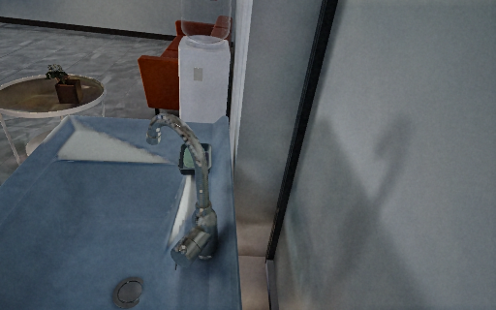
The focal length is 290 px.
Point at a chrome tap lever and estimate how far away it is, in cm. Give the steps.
Position in the image: (186, 257)
Endpoints: (175, 262), (195, 243)
Size in pixels = √((195 - 175)² + (262 - 243)²) = 28 px
Real size ≈ 4.7 cm
Distance from the camera = focal length × real size / size in pixels = 290 × 4.7 / 28 = 48.7 cm
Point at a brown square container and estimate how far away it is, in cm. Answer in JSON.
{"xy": [75, 88], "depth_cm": 171.2}
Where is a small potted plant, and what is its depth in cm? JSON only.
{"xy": [58, 74], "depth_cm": 167.8}
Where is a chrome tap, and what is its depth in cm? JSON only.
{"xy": [207, 245], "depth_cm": 53.8}
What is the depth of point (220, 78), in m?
1.65
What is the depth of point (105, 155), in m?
0.80
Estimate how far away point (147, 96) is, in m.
2.37
